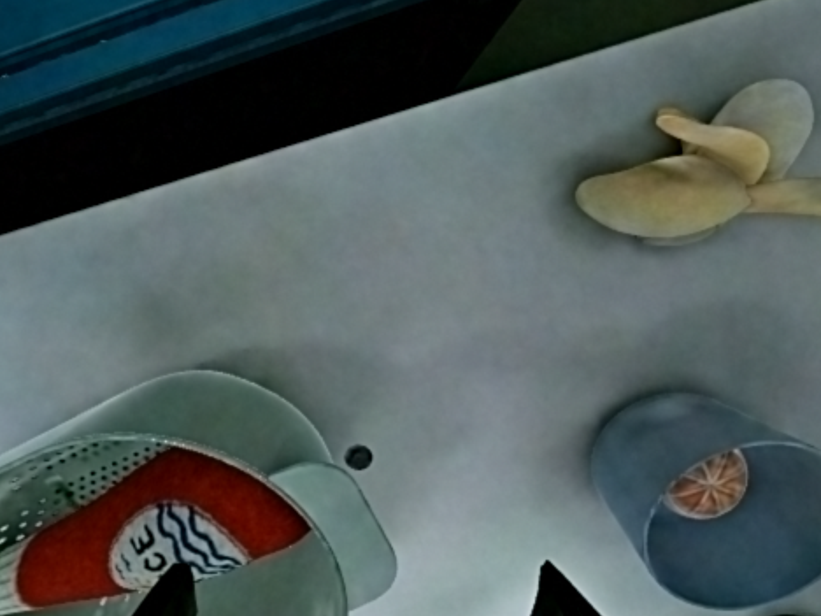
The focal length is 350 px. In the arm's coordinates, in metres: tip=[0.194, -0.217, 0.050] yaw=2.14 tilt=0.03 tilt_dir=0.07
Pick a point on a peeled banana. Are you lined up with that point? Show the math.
Peeled banana: pixel (778, 111)
Spot straight below the gripper: (369, 348)
Offset right in the picture ≈ 0.193 m
Offset up in the picture ≈ 0.138 m
Picture right, in the arm's axes = (cos(yaw), sin(yaw)) = (cos(2.14), sin(2.14)) = (-0.539, 0.842)
Picture up, in the arm's axes = (-sin(yaw), cos(yaw)) = (-0.842, -0.539)
Move = offset right × picture right + offset up × picture up = 0.193 × (-0.539, 0.842) + 0.138 × (-0.842, -0.539) = (-0.220, 0.088) m
Target = tip + move = (0.194, -0.217) + (-0.220, 0.088) = (-0.026, -0.129) m
Length of the move = √((-0.220)² + 0.088²) = 0.237 m
Lined up (within 0.02 m)? 0.237 ≥ 0.02, so no
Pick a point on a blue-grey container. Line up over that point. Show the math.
Blue-grey container: pixel (774, 537)
Spot straight below the gripper: (369, 348)
Offset right in the picture ≈ 0.246 m
Offset up in the picture ≈ -0.103 m
Picture right, in the arm's axes = (cos(yaw), sin(yaw)) = (cos(2.14), sin(2.14)) = (-0.539, 0.842)
Picture up, in the arm's axes = (-sin(yaw), cos(yaw)) = (-0.842, -0.539)
Move = offset right × picture right + offset up × picture up = 0.246 × (-0.539, 0.842) + (-0.103) × (-0.842, -0.539) = (-0.046, 0.263) m
Target = tip + move = (0.194, -0.217) + (-0.046, 0.263) = (0.148, 0.046) m
Length of the move = √((-0.046)² + 0.263²) = 0.267 m
Already lined up (within 0.02 m)? 0.267 ≥ 0.02, so no
